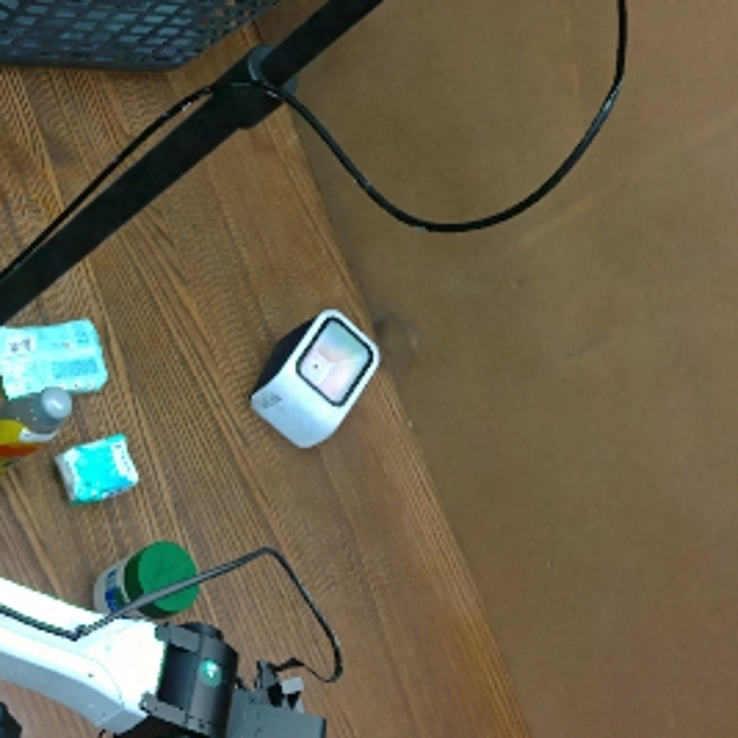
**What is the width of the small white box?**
Roughly 0.14 metres.

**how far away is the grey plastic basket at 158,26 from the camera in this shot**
It's 1.68 metres away.

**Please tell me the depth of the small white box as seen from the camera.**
The small white box sits about 1.77 metres away.

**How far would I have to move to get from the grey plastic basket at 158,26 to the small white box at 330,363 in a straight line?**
Around 0.41 metres.

